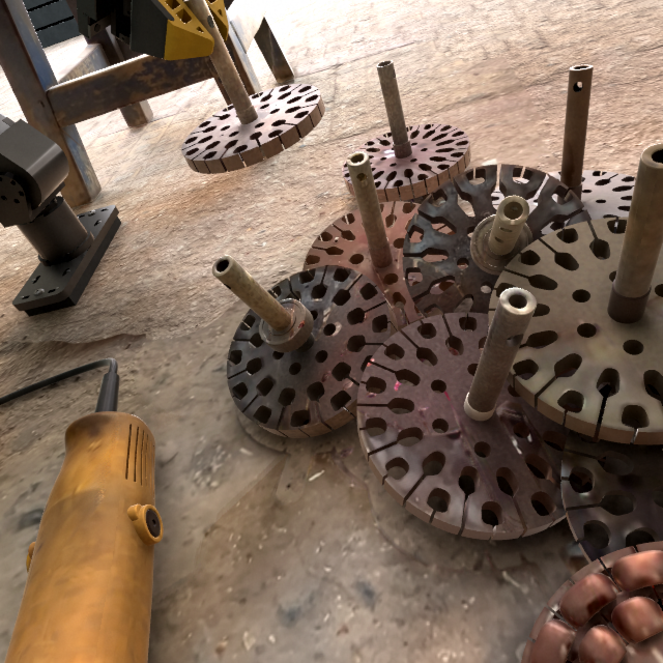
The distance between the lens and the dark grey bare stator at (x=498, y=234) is 30.3 cm.
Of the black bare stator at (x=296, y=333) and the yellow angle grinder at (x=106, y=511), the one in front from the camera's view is the yellow angle grinder.
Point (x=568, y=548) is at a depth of 27.9 cm.
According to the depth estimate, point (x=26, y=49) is 71.3 cm from the camera.
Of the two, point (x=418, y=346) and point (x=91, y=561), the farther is point (x=418, y=346).
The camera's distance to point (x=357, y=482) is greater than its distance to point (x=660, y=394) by 7.4 cm.
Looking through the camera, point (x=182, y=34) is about 42.2 cm away.
